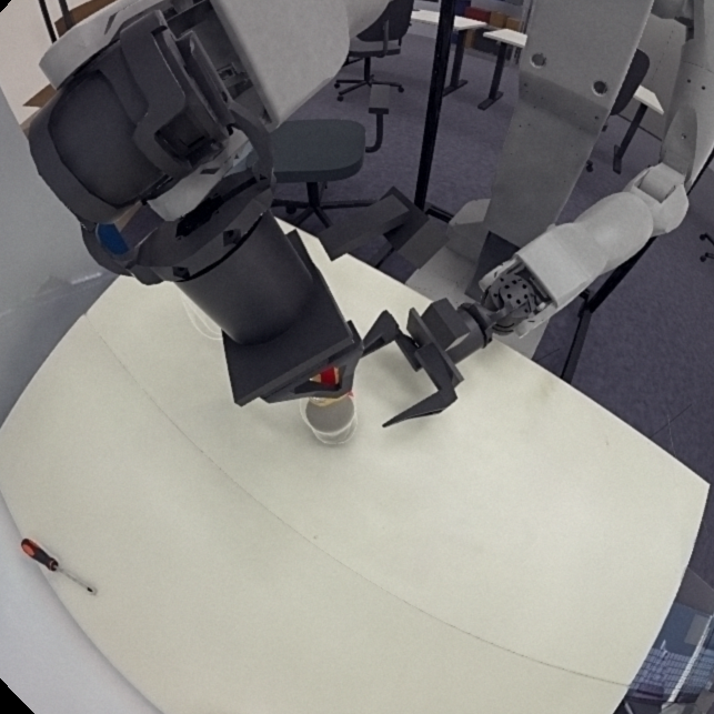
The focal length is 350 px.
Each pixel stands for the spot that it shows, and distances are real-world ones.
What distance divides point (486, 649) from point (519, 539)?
159mm

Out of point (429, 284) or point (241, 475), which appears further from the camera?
point (429, 284)

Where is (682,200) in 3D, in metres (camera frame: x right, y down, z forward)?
(0.567, -0.272, 0.371)

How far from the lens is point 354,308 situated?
0.537 meters

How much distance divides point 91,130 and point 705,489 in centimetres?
82.8

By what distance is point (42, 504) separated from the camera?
38.9cm

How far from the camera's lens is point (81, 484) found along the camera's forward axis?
41.1 cm

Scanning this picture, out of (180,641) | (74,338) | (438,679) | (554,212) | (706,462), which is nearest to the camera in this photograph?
(438,679)

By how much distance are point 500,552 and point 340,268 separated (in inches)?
19.54

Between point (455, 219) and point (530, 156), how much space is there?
0.555 m

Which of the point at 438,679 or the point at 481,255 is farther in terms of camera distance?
the point at 481,255

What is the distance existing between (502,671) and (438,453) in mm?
329

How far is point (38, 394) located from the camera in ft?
1.562

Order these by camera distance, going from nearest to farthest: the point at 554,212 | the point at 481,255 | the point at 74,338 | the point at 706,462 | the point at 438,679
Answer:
the point at 438,679
the point at 74,338
the point at 554,212
the point at 481,255
the point at 706,462

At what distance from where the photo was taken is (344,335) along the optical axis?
0.159m

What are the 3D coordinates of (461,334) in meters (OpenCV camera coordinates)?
(0.096, -0.020, 0.310)

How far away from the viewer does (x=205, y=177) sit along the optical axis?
4.73 inches

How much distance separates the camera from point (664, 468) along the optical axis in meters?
0.396

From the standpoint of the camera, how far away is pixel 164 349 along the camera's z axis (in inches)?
20.15

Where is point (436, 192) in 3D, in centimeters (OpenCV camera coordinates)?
(44.2, -92.7, 177.3)

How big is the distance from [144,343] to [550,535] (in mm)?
686

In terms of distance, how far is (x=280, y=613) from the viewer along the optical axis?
34.7 centimetres

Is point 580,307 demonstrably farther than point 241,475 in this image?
Yes
